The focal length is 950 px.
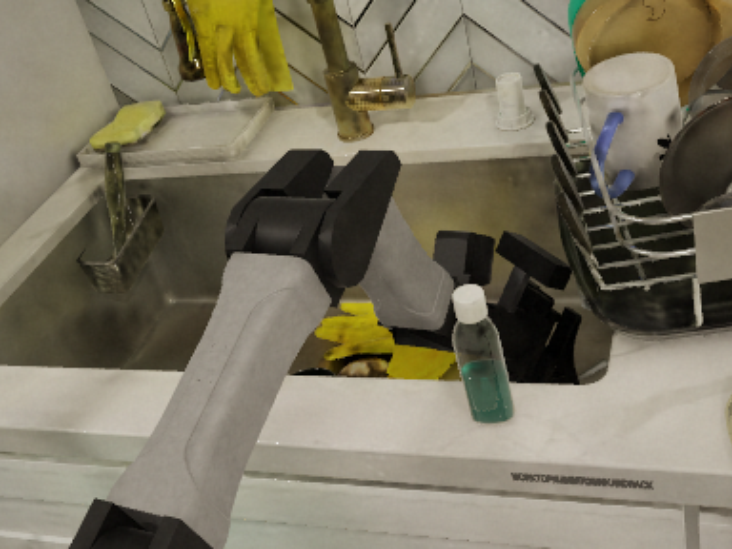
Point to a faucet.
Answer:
(338, 77)

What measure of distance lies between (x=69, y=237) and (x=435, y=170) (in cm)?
48.6

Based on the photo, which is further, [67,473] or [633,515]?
[67,473]

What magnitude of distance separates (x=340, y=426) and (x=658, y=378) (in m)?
0.258

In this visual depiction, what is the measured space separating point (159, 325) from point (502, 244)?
60.1 centimetres

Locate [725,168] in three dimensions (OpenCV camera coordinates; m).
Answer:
(0.303, -0.089, 0.806)

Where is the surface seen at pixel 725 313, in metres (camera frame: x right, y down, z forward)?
(0.295, 0.032, 0.787)

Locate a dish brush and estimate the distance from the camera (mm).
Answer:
(117, 199), 1297 mm

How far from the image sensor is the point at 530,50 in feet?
3.933

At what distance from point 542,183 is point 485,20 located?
0.225m

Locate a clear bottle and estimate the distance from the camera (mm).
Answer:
(477, 387), 727 mm

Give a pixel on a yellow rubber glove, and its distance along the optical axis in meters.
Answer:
[237, 29], 1.172 meters

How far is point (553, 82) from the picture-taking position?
121.6cm

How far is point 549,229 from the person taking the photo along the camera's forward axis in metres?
1.173

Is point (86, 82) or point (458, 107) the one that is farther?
point (86, 82)

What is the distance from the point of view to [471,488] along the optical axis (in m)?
0.780

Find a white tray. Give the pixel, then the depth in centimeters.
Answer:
(180,130), 136.3 centimeters

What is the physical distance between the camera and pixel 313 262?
65.3cm

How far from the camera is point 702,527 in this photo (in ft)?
2.324

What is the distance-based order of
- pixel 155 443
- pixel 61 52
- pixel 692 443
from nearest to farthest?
1. pixel 155 443
2. pixel 692 443
3. pixel 61 52

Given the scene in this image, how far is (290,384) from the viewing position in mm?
850

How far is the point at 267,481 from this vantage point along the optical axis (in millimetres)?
844
